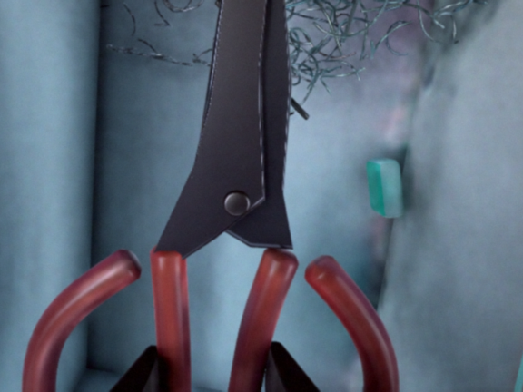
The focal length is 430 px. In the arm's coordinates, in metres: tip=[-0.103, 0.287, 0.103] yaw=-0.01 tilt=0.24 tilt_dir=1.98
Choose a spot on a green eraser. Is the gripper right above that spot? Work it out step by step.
Green eraser: pixel (385, 175)
Spot straight below the gripper: (239, 235)
Offset right in the picture ≈ 0.064 m
Offset up in the picture ≈ 0.038 m
Picture right, in the arm's axes = (cos(yaw), sin(yaw)) = (cos(-0.01), sin(-0.01)) = (1.000, -0.010)
Picture up, in the arm's axes = (-sin(yaw), cos(yaw)) = (0.010, 1.000)
Move = offset right × picture right + offset up × picture up = 0.064 × (1.000, -0.010) + 0.038 × (0.010, 1.000) = (0.064, 0.037) m
New position = tip + move = (-0.103, 0.287) + (0.064, 0.037) = (-0.039, 0.324) m
Length of the move = √(0.064² + 0.037²) = 0.074 m
Lined up (within 0.02 m)? 0.074 ≥ 0.02, so no
